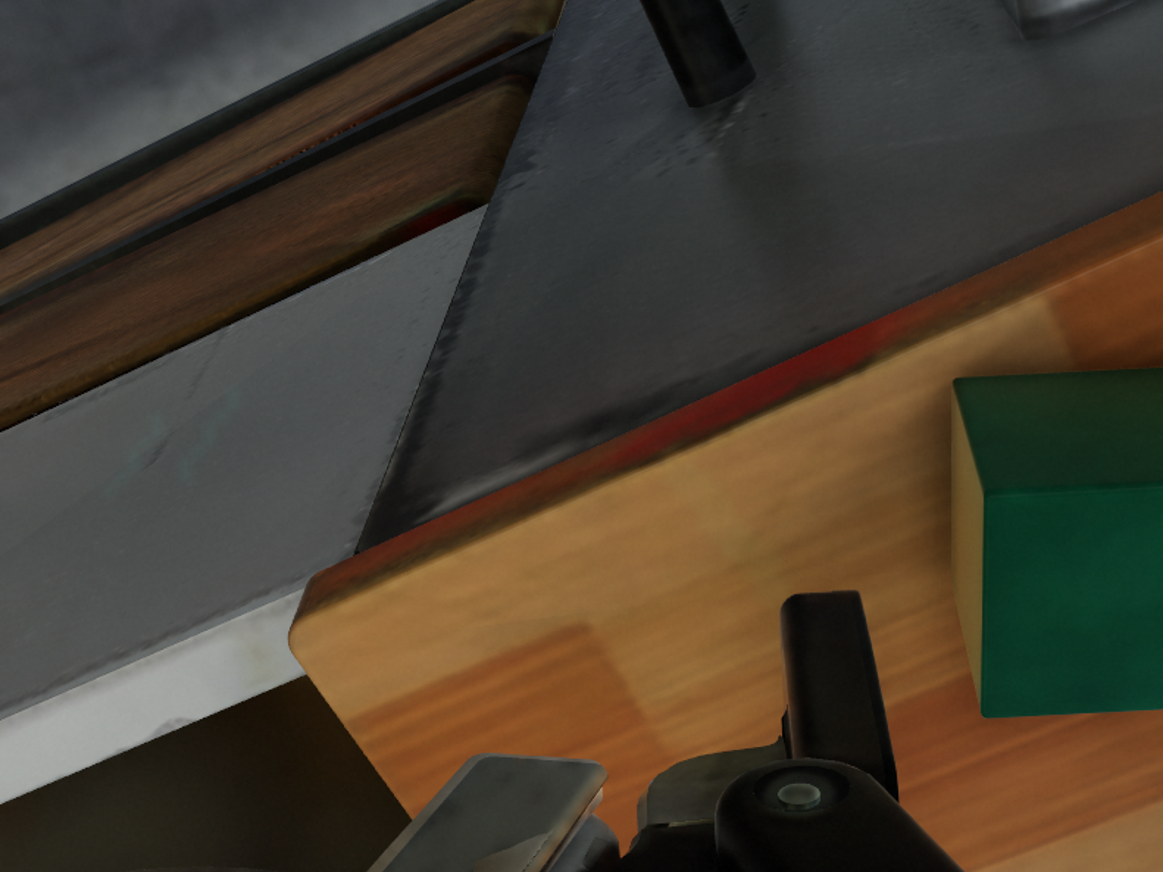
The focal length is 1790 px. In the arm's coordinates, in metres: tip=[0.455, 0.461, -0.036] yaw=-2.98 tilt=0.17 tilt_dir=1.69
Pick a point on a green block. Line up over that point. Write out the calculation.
Green block: pixel (1051, 518)
Spot straight below the gripper: (1073, 528)
Gap right in the picture ~ -0.002 m
Gap up in the picture ~ 0.001 m
Picture right, in the arm's axes = (cos(yaw), sin(yaw)) = (cos(-2.98), sin(-2.98)) = (-0.987, -0.161)
Picture up, in the arm's axes = (-sin(yaw), cos(yaw)) = (0.161, -0.987)
Move = gap right * picture right + gap up * picture up = -0.002 * (-0.987, -0.161) + 0.001 * (0.161, -0.987) = (0.002, -0.001) m
Goal = tip + move = (0.455, 0.461) + (0.002, -0.001) = (0.457, 0.460) m
Length of the move = sqrt(0.002**2 + (-0.001)**2) = 0.002 m
Lined up already (within 0.02 m)? 0.002 < 0.02, so yes
